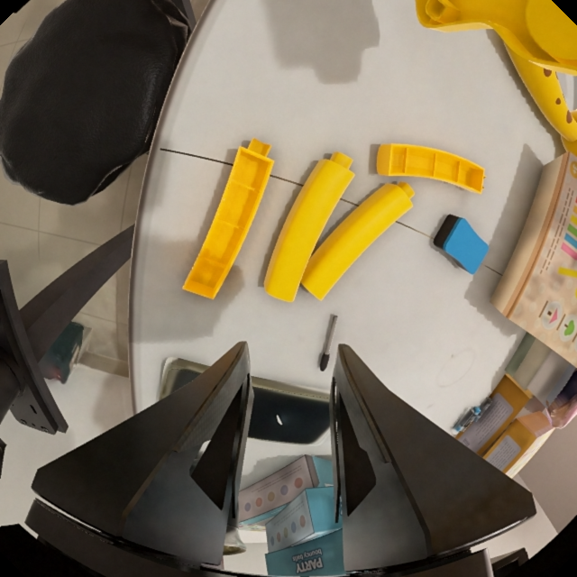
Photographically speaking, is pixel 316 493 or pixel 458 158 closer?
pixel 458 158

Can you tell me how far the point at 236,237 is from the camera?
0.16m

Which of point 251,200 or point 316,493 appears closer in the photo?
point 251,200

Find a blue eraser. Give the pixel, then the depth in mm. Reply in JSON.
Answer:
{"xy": [462, 239], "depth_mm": 173}

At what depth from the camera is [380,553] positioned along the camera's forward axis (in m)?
0.03

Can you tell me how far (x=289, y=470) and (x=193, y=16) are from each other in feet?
3.35

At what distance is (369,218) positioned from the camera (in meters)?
0.15

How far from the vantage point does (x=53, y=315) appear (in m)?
0.23

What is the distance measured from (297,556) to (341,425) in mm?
269

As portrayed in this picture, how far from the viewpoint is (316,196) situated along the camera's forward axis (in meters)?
0.14

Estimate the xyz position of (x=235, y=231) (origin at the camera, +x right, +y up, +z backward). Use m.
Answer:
(-0.032, 0.035, -0.158)

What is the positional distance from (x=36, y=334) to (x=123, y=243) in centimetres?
29.2

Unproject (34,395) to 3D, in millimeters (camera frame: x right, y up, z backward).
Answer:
(-254, -107, -168)

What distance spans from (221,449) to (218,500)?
0.02 metres

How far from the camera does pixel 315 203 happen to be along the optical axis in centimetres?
14.4

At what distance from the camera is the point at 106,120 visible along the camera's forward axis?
0.25 m

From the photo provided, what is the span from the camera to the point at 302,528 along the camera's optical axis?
200mm

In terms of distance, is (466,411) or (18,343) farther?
(466,411)
